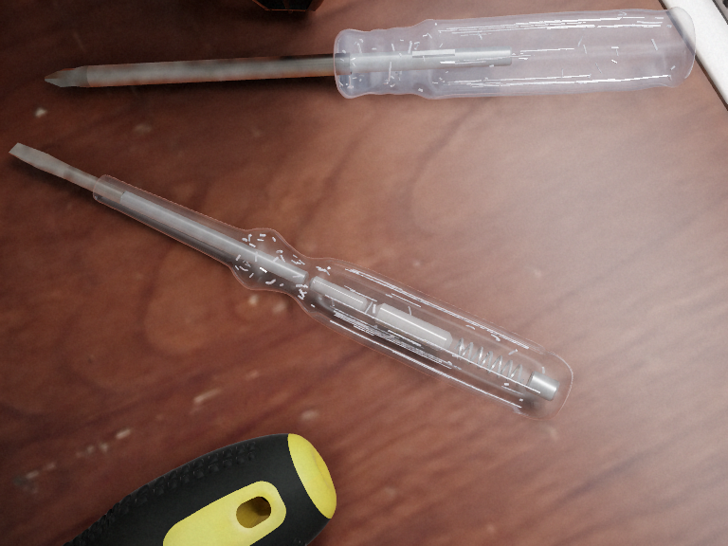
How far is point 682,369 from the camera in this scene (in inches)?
7.04

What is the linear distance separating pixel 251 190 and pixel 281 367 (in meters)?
0.041

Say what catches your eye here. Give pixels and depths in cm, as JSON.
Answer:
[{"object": "small clear handled screwdriver", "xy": [399, 312], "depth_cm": 17.1}]

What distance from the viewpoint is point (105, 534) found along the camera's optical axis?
0.156m

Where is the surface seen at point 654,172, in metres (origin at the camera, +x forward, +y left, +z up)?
(0.190, -0.064, 0.022)

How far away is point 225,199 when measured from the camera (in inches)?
7.65

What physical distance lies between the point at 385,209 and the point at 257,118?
37 millimetres

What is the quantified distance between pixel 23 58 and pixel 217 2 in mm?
48

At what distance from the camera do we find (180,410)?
7.21 inches

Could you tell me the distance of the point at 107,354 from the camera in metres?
0.187

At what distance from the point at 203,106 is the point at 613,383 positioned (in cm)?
11.0

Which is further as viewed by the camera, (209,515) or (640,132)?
(640,132)

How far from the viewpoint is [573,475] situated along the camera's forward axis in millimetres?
175

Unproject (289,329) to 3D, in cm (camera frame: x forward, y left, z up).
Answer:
(18.6, 1.6, -1.2)

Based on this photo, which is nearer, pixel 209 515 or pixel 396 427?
pixel 209 515

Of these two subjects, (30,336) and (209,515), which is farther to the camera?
(30,336)

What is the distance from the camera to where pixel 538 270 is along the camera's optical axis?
186 mm

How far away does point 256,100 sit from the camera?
20.0 cm
